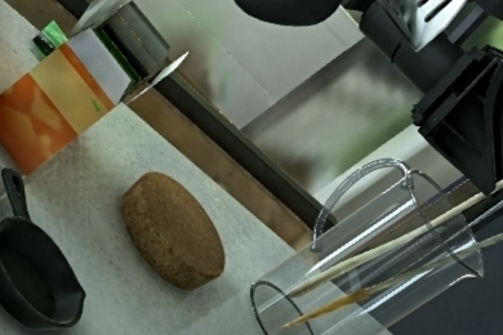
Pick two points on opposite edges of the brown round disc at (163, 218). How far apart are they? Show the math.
Real size ~ 11.1 cm
Opposite edges: (138, 180), (206, 283)
Apparent size = sqrt((206 - 138)**2 + (283 - 180)**2) = 123 px
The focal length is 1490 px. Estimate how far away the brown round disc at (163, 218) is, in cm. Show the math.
Depth = focal length * real size / apparent size = 1490 * 11.1 / 123 = 134.5 cm
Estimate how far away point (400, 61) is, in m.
1.400
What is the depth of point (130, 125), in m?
1.465
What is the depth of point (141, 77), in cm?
130.7
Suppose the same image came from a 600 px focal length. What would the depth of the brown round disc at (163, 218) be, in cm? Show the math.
Depth = focal length * real size / apparent size = 600 * 11.1 / 123 = 54.1 cm
